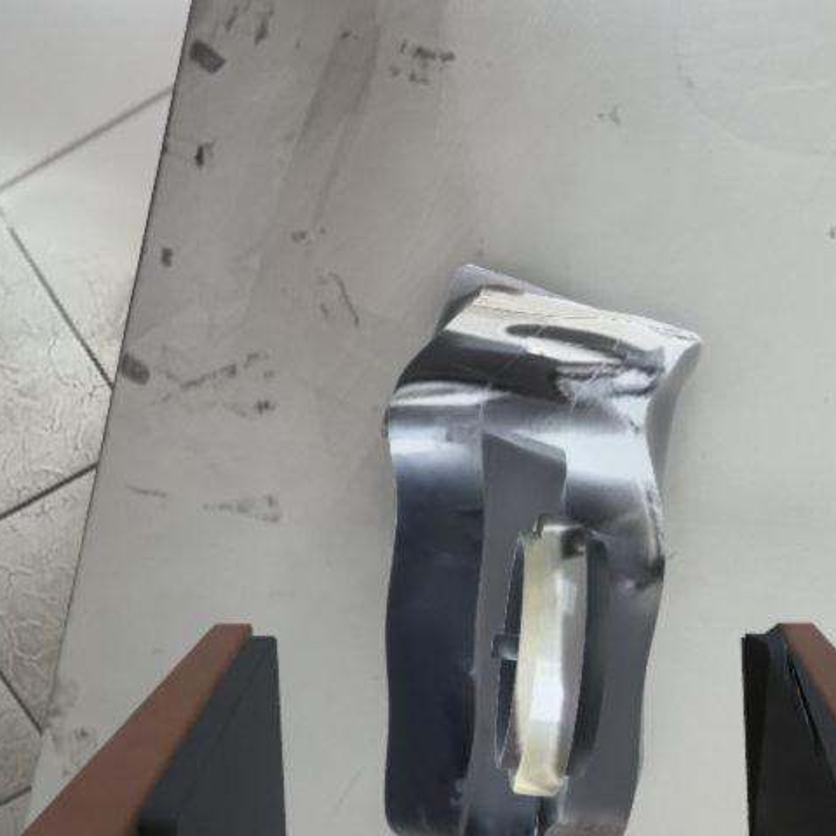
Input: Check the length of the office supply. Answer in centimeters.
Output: around 8.3 cm
